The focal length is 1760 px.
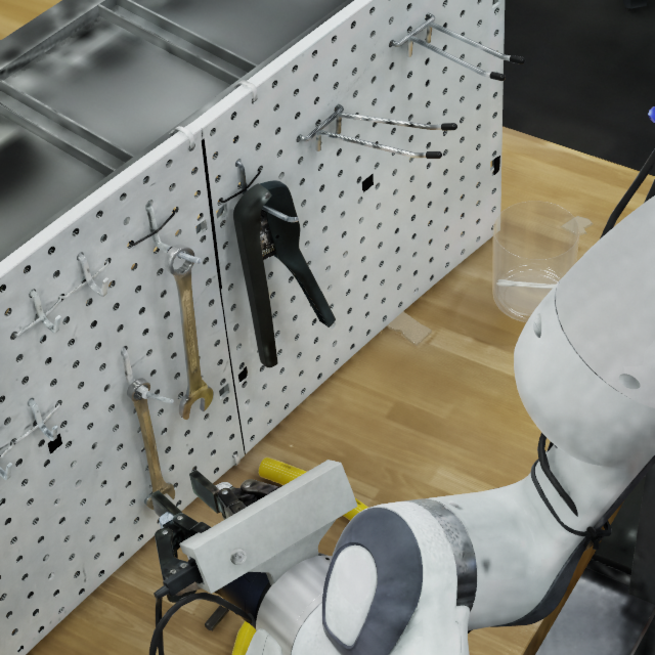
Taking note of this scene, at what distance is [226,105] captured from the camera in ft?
4.656

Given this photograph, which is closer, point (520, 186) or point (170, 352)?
point (170, 352)

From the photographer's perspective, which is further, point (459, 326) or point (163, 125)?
point (459, 326)

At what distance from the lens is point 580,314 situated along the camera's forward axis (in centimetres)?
102.1

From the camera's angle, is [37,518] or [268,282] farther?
[268,282]

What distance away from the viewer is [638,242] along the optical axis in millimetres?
997

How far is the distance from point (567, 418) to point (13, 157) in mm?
575

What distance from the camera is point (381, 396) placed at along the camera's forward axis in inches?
68.47

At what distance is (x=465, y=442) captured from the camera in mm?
1694

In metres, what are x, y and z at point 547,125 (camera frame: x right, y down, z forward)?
(0.393, -0.362, 3.151)

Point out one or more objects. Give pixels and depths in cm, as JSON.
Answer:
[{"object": "black pliers", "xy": [248, 221], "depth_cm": 147.1}, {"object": "larger wrench", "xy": [183, 277], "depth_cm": 142.3}, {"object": "double wire hook", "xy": [492, 75], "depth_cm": 151.0}, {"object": "smaller wrench", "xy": [143, 418], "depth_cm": 151.1}]

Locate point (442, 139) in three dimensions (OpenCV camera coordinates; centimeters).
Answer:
(11.2, -18.3, 171.8)

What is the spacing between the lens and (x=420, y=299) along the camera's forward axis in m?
1.829

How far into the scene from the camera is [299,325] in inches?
65.66

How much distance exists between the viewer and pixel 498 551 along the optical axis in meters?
1.211

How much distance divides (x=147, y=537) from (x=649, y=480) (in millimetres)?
732

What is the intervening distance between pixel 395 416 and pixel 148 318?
344 mm

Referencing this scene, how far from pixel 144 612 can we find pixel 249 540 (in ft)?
1.144
